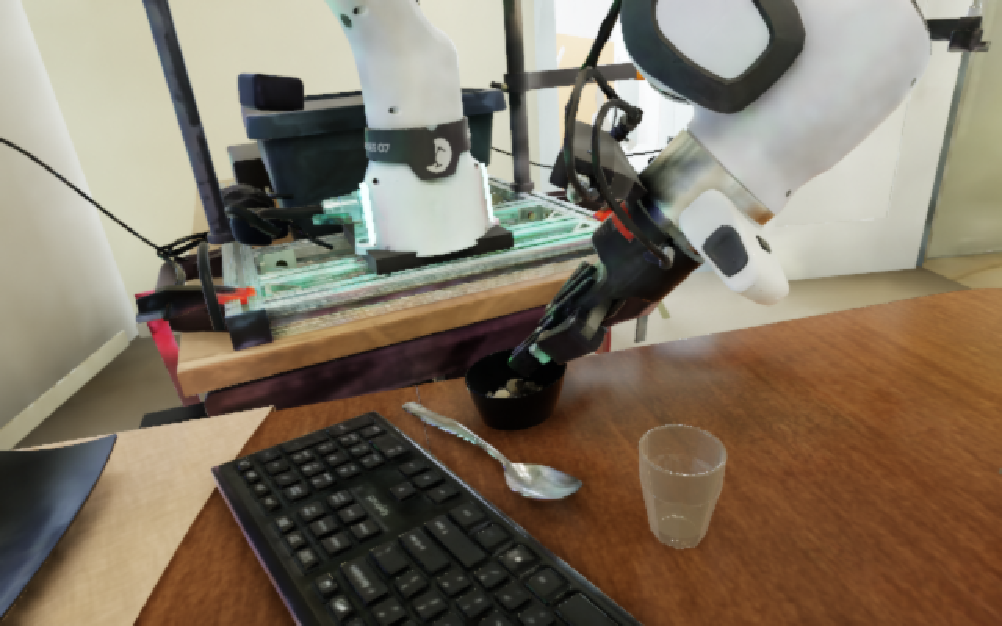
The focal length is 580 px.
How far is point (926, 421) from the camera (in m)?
0.460
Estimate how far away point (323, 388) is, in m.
0.640
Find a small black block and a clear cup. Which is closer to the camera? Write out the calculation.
Small black block: pixel (251, 94), depth ≈ 82.7 cm
Clear cup: pixel (667, 454), depth ≈ 37.8 cm
Compare the depths: 37.8 < 82.7
Answer: clear cup
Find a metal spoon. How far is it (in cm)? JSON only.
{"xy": [528, 484], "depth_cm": 42.4}
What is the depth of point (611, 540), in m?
0.372
